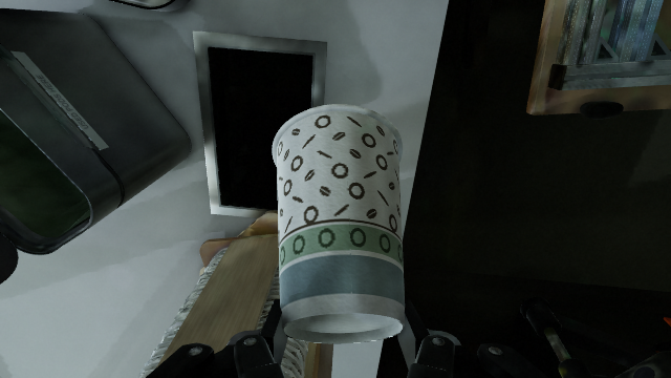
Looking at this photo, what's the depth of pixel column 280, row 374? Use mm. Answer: 99 millimetres
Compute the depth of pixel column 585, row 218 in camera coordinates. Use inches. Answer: 58.8 inches
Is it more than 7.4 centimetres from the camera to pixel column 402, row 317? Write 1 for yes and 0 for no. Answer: 1
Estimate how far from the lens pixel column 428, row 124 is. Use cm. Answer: 135.5 centimetres
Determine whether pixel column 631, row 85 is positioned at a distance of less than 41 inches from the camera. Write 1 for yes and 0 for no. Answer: 1
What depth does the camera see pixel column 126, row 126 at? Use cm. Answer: 41.3 centimetres
